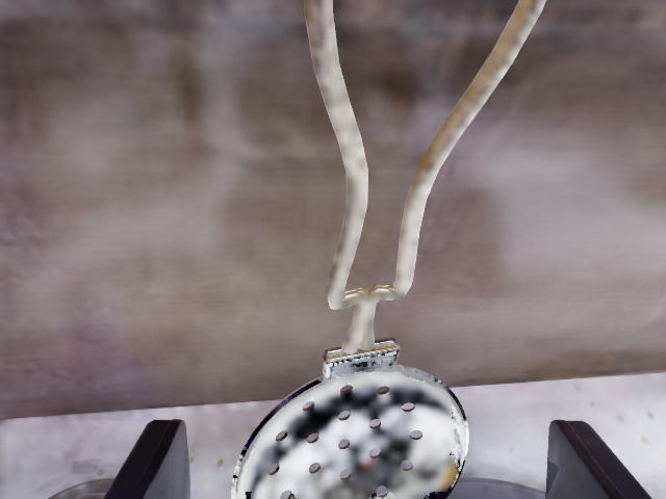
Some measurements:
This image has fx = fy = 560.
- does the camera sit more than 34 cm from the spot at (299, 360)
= No.
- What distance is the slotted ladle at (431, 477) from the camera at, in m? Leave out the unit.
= 0.110
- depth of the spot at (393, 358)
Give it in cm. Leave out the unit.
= 8.8
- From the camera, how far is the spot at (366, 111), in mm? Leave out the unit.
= 123
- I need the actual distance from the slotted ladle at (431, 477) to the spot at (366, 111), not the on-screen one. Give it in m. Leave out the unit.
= 0.077
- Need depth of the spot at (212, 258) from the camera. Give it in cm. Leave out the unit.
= 14.6
